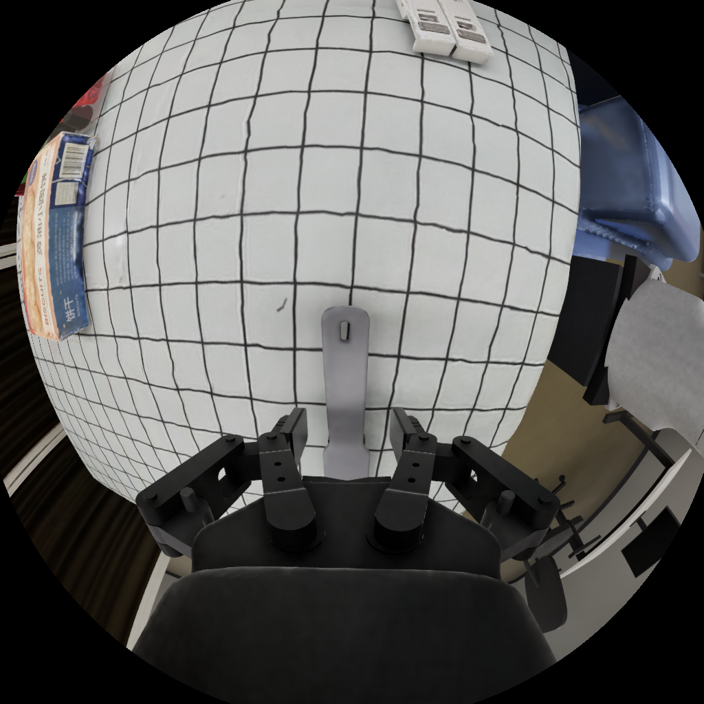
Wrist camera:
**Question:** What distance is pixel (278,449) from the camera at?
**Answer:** The distance from the camera to pixel (278,449) is 9.6 cm.

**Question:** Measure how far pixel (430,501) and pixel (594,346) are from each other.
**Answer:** The distance from pixel (430,501) to pixel (594,346) is 27.5 cm.

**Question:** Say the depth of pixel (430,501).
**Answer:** In camera coordinates, pixel (430,501) has a depth of 6.7 cm.

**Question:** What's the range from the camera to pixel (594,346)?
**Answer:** Pixel (594,346) appears at a camera distance of 19.0 cm.

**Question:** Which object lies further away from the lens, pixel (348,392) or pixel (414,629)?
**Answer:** Comparing pixel (414,629) and pixel (348,392), the more distant object is pixel (348,392).

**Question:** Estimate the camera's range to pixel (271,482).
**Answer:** The distance from the camera to pixel (271,482) is 6.7 cm.

